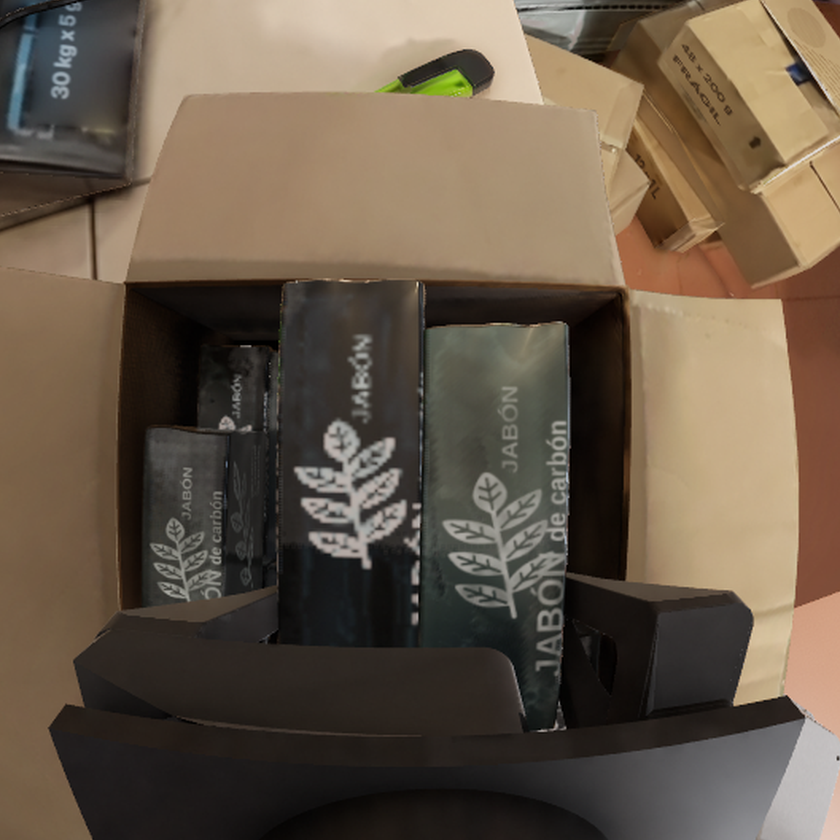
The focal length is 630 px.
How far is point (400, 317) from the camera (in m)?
0.149
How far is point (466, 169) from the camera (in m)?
0.235
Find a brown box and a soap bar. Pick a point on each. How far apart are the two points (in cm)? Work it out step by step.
Brown box: at (770, 73), depth ~ 84.2 cm
Soap bar: at (476, 454), depth ~ 14.5 cm
Gap across the image ~ 77.8 cm
Depth gap = 84.2 - 14.5 = 69.7 cm
Total distance = sqrt(gap across the image**2 + depth gap**2) = sqrt(77.8**2 + 69.7**2) = 104.5 cm
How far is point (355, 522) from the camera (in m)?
0.145
